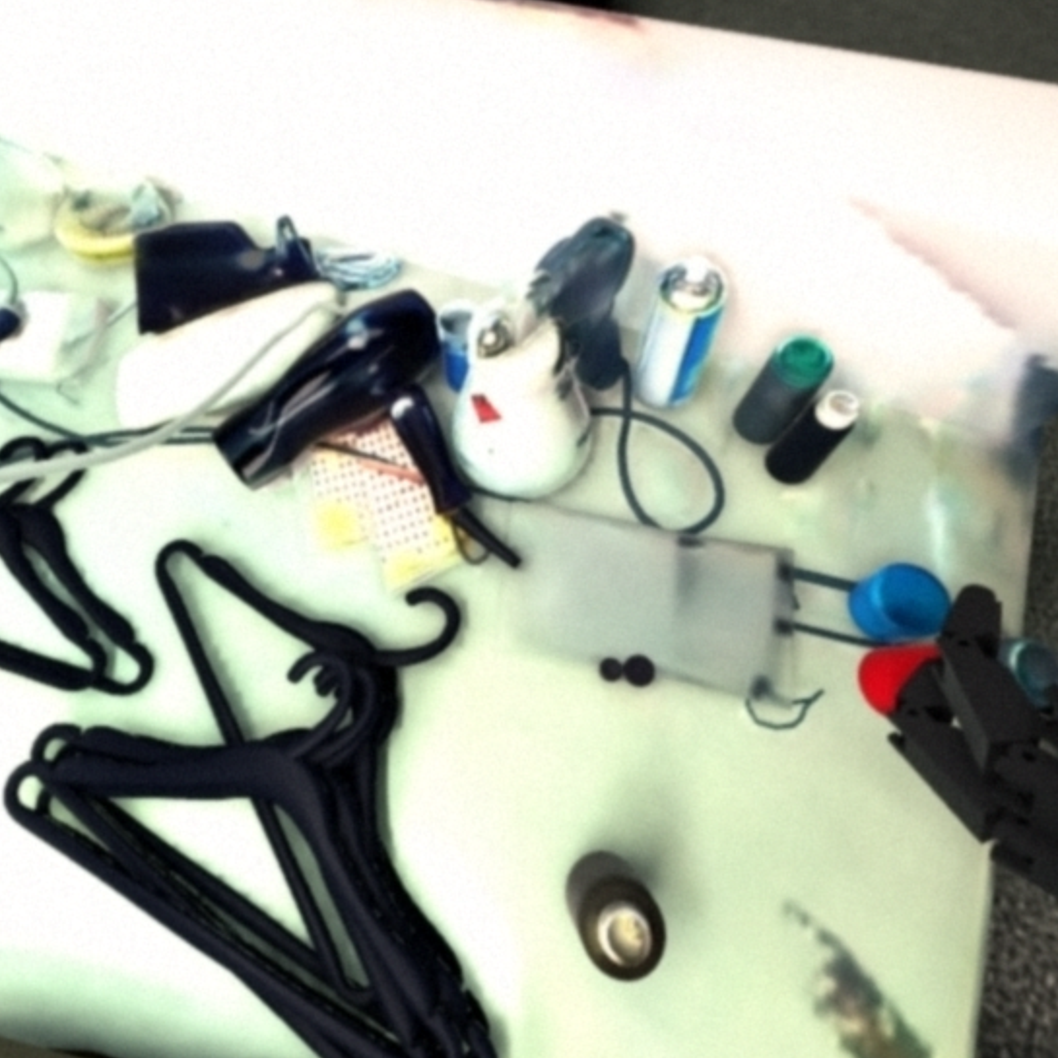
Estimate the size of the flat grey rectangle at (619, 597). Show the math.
True size ≈ 22.0 cm
Edges: (503, 576), (793, 630)
Apparent size = √((793 − 503)² + (630 − 576)²) = 295 px
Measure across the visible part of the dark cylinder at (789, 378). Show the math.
True size ≈ 9.9 cm
Edges: (744, 438), (818, 340)
Apparent size = √((818 − 744)² + (438 − 340)²) = 123 px
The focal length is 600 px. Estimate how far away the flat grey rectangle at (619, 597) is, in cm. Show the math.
Depth = focal length × true size / apparent size = 600 × 22.0 / 295 = 44.7 cm
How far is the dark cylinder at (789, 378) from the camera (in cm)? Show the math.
Depth = focal length × true size / apparent size = 600 × 9.9 / 123 = 48.3 cm
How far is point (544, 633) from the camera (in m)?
0.47
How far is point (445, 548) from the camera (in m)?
0.50
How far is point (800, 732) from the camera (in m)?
0.43
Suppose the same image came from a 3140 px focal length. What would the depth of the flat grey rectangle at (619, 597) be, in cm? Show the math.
Depth = focal length × true size / apparent size = 3140 × 22.0 / 295 = 234.2 cm
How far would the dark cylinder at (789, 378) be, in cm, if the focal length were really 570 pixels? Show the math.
Depth = focal length × true size / apparent size = 570 × 9.9 / 123 = 45.9 cm
